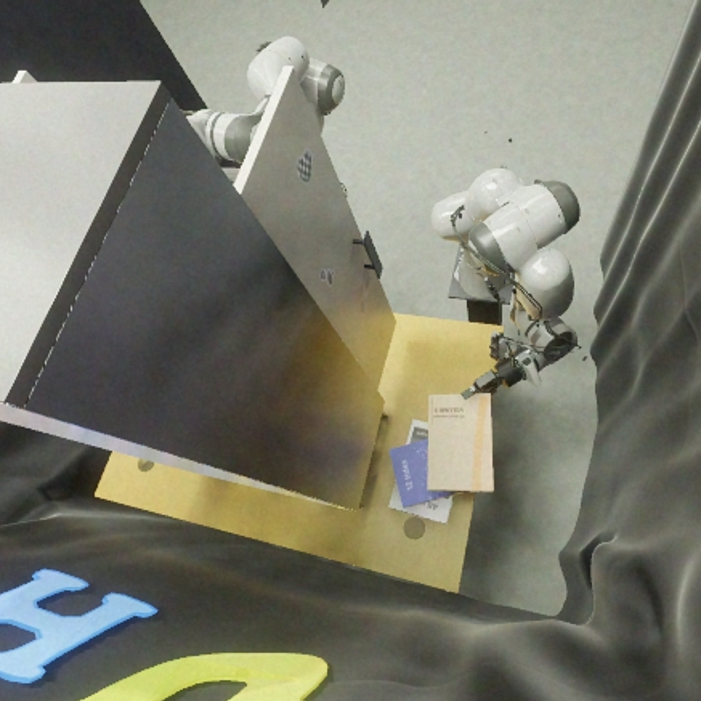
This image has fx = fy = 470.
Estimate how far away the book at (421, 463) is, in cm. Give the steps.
Physical size: about 16.3 cm
Edge pixels: (416, 442), (432, 500)
Apparent size = sqrt((432 - 416)^2 + (500 - 442)^2) = 60 px
Distance from the camera = focal length * physical size / apparent size = 470 * 16.3 / 60 = 127.7 cm
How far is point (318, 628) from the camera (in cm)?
105.8
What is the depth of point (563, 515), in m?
1.94
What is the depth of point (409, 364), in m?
1.49
